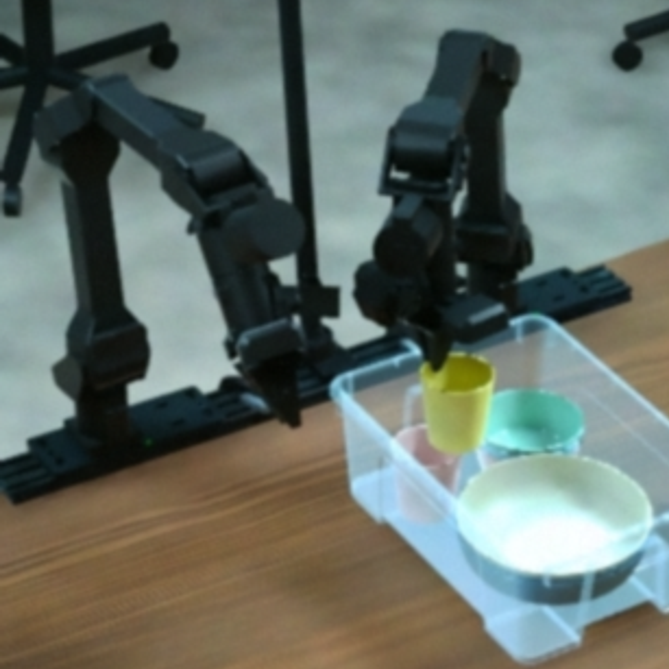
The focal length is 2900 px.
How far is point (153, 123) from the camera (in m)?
2.790
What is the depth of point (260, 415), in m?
3.201
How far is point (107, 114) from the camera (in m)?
2.828
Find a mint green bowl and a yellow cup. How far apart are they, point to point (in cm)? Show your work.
Mint green bowl: pixel (537, 426), depth ≈ 317.6 cm
Yellow cup: pixel (454, 406), depth ≈ 294.7 cm
Offset in the image plane ≈ 7.8 cm
Depth offset = 317.6 − 294.7 = 22.9 cm
Straight-line distance = √(offset in the image plane² + depth offset²) = √(7.8² + 22.9²) = 24.2 cm
